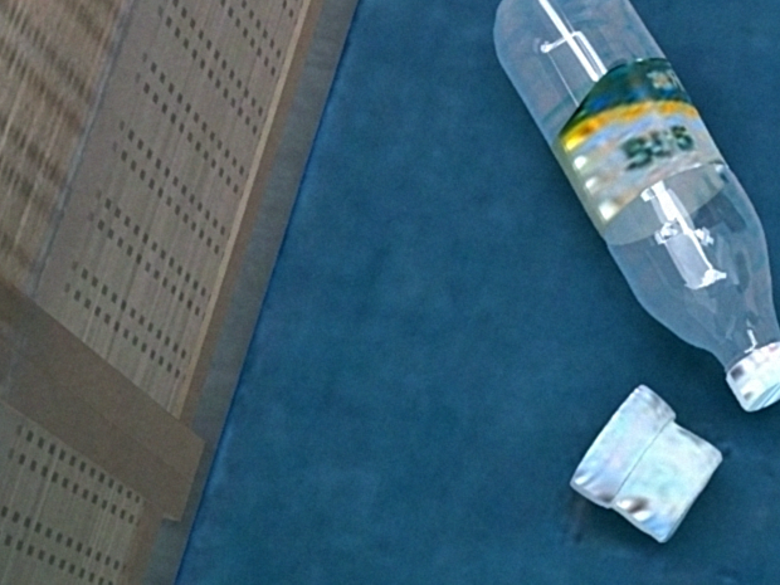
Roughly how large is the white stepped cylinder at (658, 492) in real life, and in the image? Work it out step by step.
Physical size ~ 4.8 cm
Edges: (636, 526), (696, 435)
Apparent size = sqrt((696 - 636)**2 + (526 - 435)**2) = 109 px
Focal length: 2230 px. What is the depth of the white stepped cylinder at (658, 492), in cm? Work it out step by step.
Distance = focal length * physical size / apparent size = 2230 * 4.8 / 109 = 98.2 cm
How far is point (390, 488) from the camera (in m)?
1.032
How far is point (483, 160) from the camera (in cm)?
108.2
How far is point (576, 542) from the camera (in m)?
1.012
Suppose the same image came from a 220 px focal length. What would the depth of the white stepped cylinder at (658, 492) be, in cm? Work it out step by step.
Distance = focal length * physical size / apparent size = 220 * 4.8 / 109 = 9.7 cm
